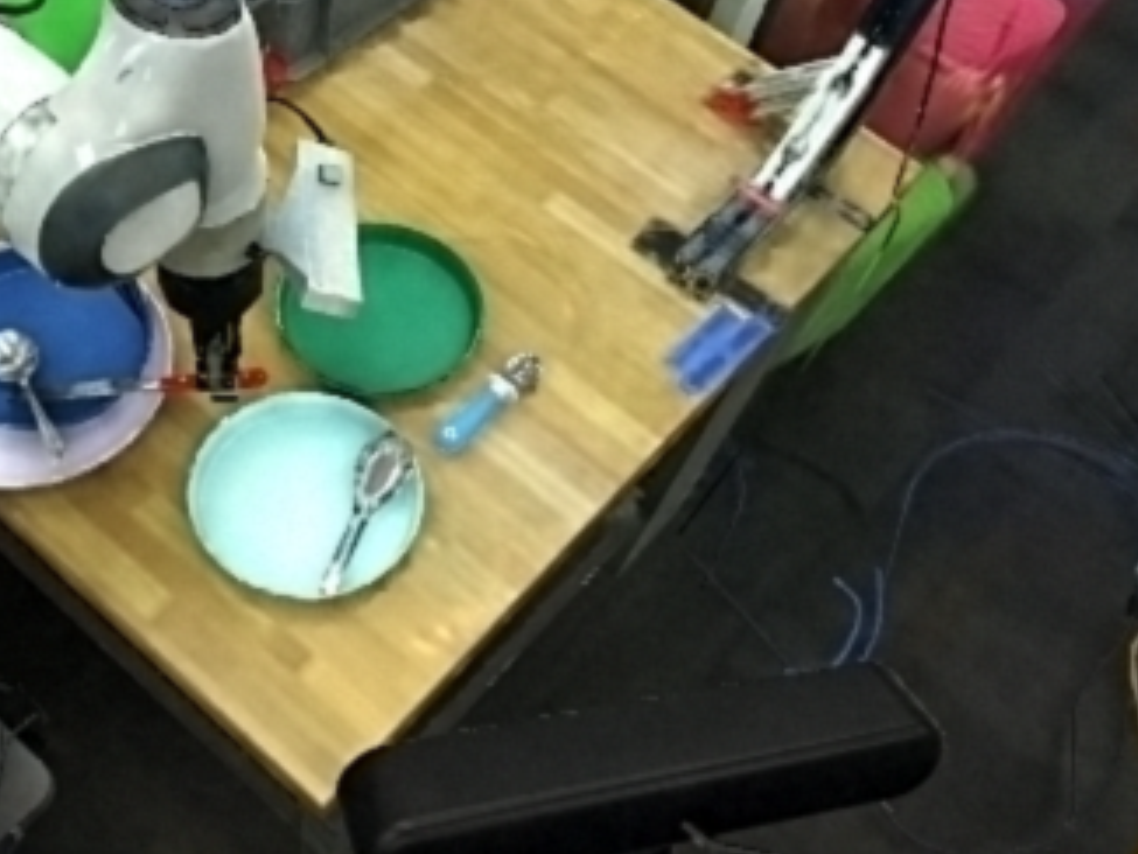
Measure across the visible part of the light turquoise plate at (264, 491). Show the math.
True size ≈ 13.0 cm
Edge pixels: (196, 457), (349, 511)
Size in the image = √((349 − 196)² + (511 − 457)²) = 162 px
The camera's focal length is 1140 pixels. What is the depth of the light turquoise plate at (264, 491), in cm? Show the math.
Depth = focal length × true size / size in the image = 1140 × 13.0 / 162 = 91.5 cm
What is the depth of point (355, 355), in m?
0.986
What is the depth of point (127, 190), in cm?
59.1
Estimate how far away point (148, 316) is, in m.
0.958
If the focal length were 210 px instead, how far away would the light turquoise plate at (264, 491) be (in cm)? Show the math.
Depth = focal length × true size / size in the image = 210 × 13.0 / 162 = 16.9 cm
